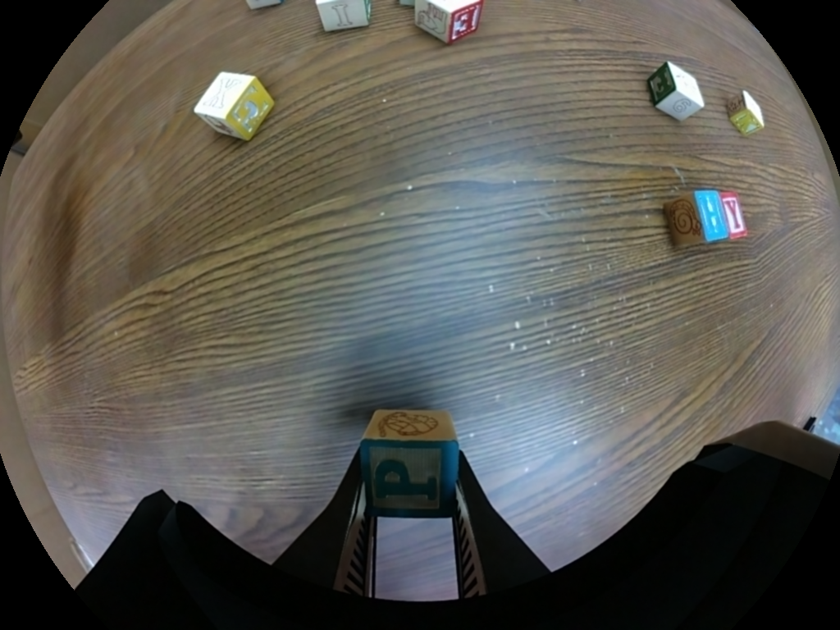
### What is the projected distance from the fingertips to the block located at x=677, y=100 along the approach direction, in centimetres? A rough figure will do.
Roughly 11cm.

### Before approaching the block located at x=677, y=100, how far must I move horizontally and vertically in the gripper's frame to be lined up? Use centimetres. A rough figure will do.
Shift 19cm right and 17cm up.

